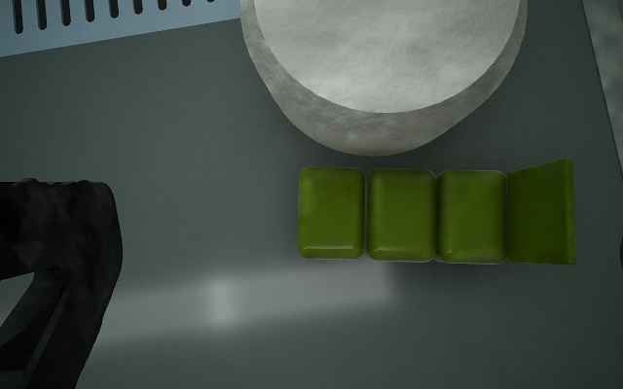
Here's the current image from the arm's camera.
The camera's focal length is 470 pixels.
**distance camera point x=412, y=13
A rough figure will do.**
0.14 metres.

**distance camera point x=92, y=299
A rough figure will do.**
0.08 metres.

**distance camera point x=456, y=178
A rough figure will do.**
0.17 metres.

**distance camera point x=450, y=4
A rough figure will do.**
0.14 metres.

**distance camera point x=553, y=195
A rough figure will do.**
0.15 metres.

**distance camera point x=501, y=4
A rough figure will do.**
0.14 metres.

